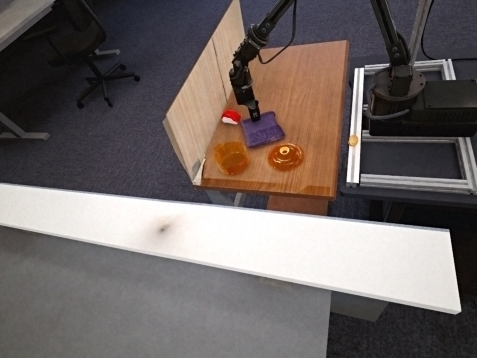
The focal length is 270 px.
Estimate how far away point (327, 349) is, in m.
1.005
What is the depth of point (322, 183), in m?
0.597
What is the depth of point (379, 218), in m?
1.074
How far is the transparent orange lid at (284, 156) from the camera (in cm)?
64.2
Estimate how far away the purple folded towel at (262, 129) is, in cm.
71.0
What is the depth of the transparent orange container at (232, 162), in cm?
67.5
